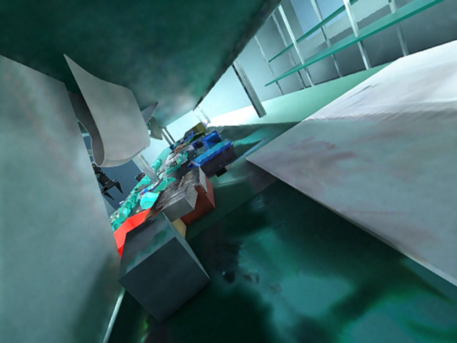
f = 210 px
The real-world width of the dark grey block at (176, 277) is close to 11.8 centimetres.
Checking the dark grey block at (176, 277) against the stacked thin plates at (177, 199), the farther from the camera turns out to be the stacked thin plates.
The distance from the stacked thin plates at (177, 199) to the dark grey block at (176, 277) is 17.9 centimetres.
